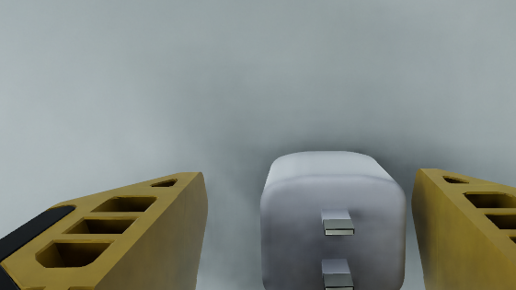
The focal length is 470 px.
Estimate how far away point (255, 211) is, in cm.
15.8
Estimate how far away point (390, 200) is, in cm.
11.3
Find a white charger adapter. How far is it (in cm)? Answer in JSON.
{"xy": [309, 226], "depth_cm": 11.4}
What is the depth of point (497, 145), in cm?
15.5
